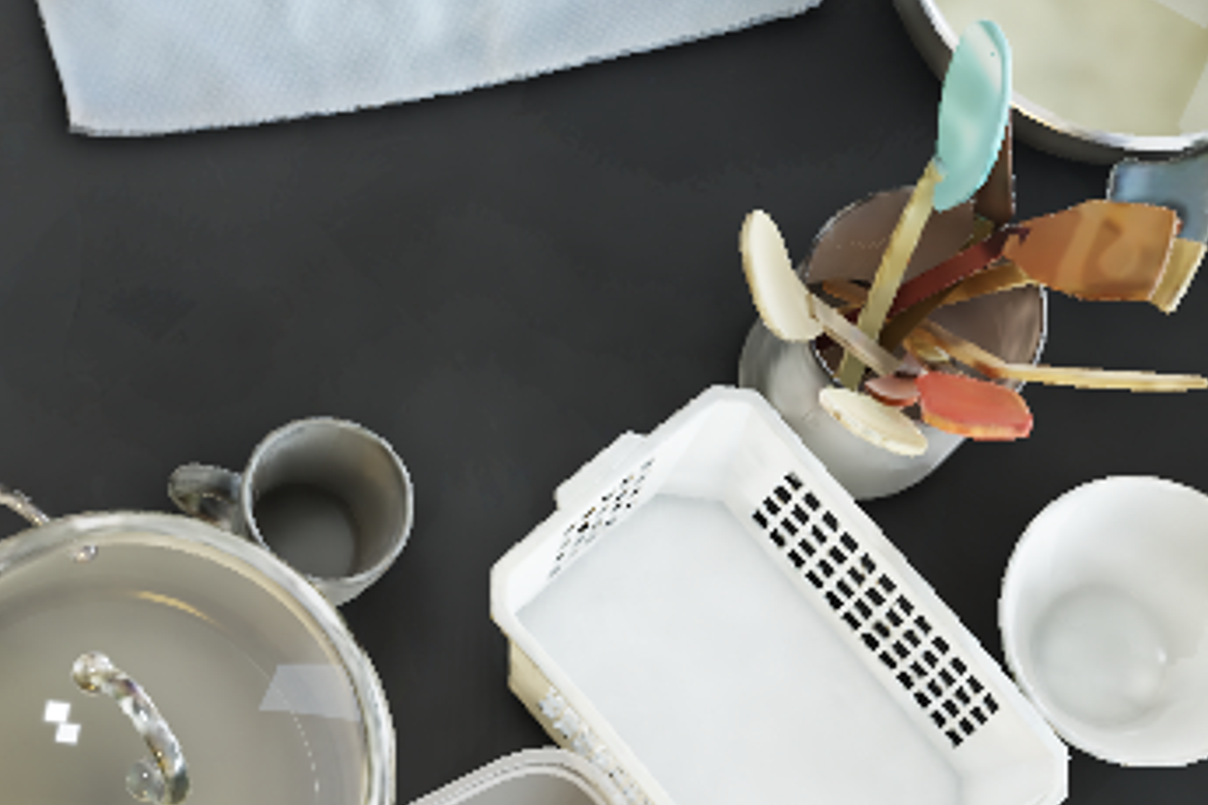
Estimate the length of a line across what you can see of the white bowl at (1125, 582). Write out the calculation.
Physical size ≈ 15.6 cm
Edge pixels: (1144, 476), (1144, 766)
Size in pixels = 766 - 476 = 290 px
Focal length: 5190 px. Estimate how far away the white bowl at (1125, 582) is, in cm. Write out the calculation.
Distance = focal length × physical size / size in pixels = 5190 × 15.6 / 290 = 279.2 cm
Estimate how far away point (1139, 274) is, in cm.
261.5
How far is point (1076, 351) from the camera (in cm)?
287.6
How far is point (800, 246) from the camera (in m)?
2.851
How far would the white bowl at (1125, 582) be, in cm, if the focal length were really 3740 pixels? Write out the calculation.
Distance = focal length × physical size / size in pixels = 3740 × 15.6 / 290 = 201.2 cm
